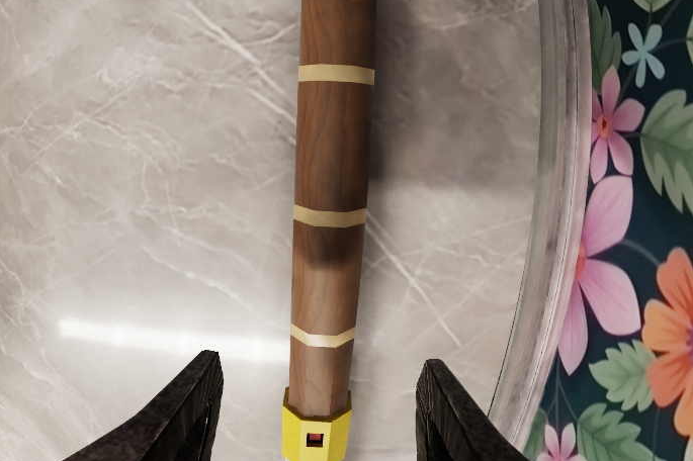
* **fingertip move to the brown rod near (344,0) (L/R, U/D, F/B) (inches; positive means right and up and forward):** [0.1, 3.5, 2.3]
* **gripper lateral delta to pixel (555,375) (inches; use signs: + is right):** 6.3
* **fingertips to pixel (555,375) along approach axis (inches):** 2.9
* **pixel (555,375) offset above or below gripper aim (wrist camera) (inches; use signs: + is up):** -4.5
